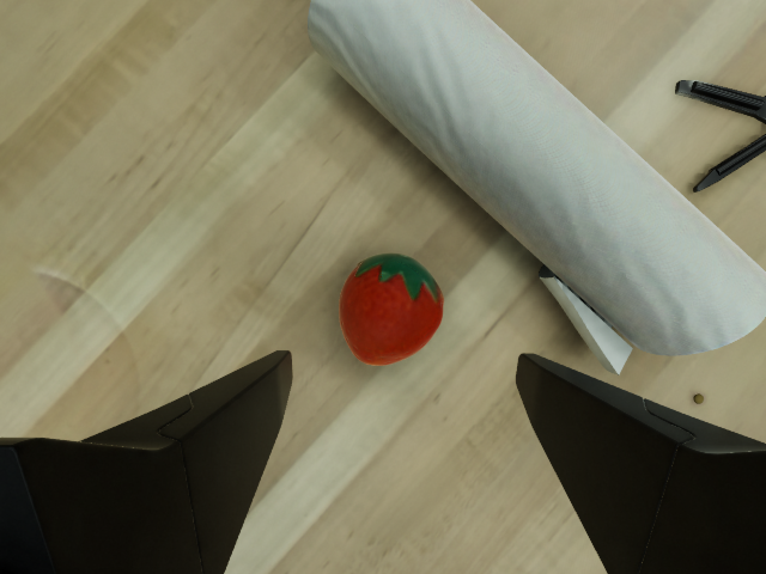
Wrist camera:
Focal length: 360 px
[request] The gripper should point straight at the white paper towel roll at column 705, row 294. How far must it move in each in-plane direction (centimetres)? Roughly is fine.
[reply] Slide 11 centimetres right and 2 centimetres up.
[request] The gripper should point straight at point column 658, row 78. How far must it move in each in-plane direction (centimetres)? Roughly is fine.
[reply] Slide 14 centimetres right and 10 centimetres up.
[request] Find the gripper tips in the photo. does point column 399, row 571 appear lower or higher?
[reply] Point column 399, row 571 is lower in the photo.
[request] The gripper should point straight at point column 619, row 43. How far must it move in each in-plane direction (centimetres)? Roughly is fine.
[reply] Slide 12 centimetres right and 12 centimetres up.
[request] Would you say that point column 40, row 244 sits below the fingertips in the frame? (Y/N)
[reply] N.
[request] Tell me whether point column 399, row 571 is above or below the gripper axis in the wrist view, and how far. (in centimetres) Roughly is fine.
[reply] Nudge it 13 centimetres down.
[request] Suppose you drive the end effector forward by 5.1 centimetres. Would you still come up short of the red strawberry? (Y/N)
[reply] N
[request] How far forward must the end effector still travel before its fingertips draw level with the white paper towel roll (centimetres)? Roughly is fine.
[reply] 2 centimetres along the approach axis.
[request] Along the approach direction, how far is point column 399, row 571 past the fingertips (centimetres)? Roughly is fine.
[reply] Around 3 centimetres to go.
